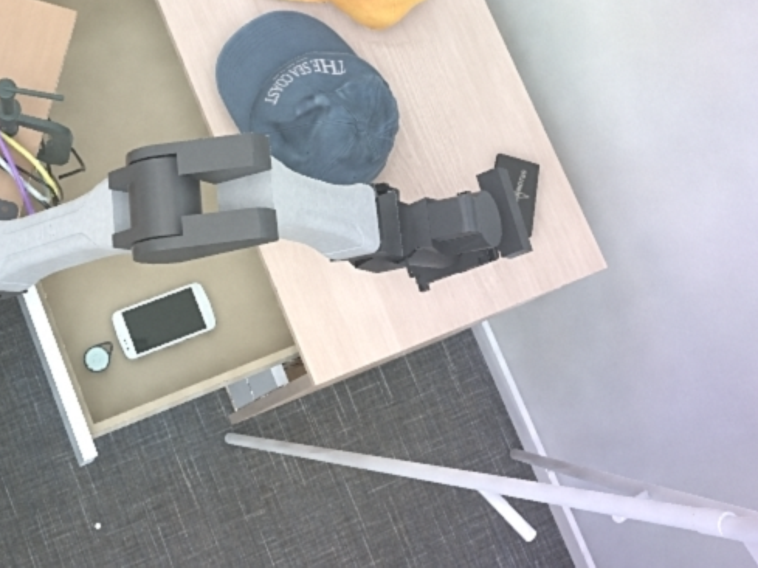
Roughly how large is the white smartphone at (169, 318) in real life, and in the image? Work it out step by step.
Actual size ≈ 13.1 cm
Opposite edges: (116, 338), (210, 303)
Size in pixels = √((210 - 116)² + (338 - 303)²) = 100 px
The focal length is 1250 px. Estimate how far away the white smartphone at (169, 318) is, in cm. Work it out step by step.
Distance from the camera = focal length × actual size / size in pixels = 1250 × 13.1 / 100 = 163.8 cm
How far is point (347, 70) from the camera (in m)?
1.490
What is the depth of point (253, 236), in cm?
100.5
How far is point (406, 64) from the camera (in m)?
1.571
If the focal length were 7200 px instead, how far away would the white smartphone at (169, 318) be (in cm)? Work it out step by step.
Distance from the camera = focal length × actual size / size in pixels = 7200 × 13.1 / 100 = 943.2 cm
